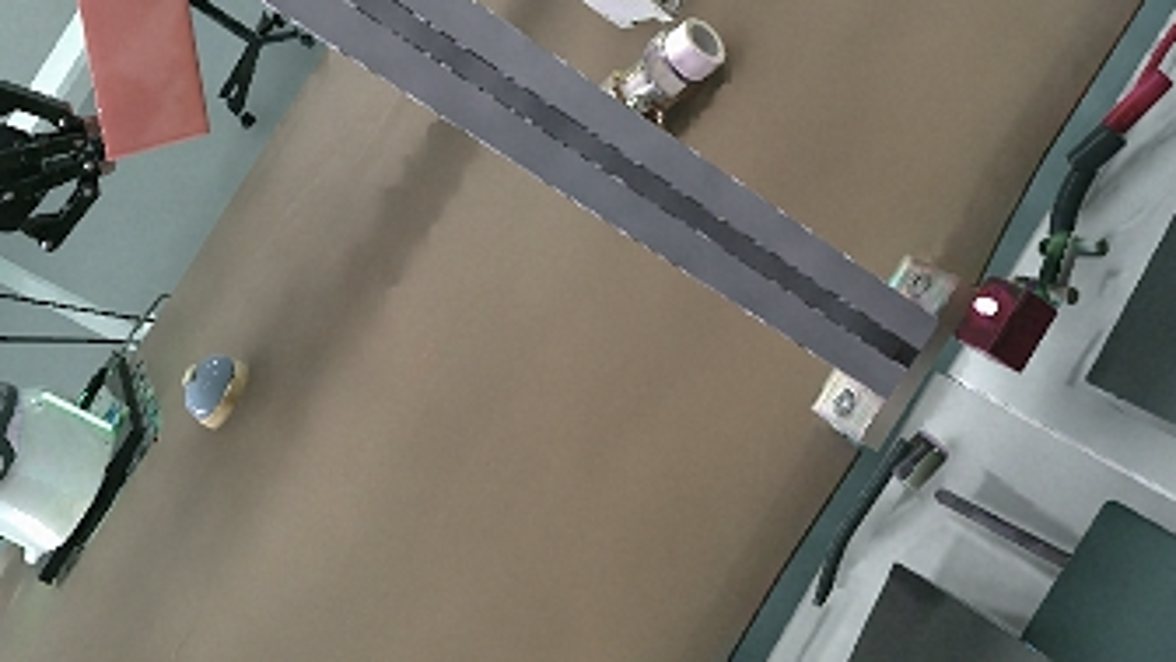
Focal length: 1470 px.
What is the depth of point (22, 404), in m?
1.461
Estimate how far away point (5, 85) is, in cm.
100.6
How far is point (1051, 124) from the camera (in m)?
0.620
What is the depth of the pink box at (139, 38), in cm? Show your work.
Physical span ≈ 6.9 cm
Opposite edges: (88, 48), (192, 28)
Span in pixels = √((192 − 88)² + (48 − 28)²) = 106 px
Depth = focal length × physical span ÷ span in pixels = 1470 × 6.9 ÷ 106 = 95.7 cm
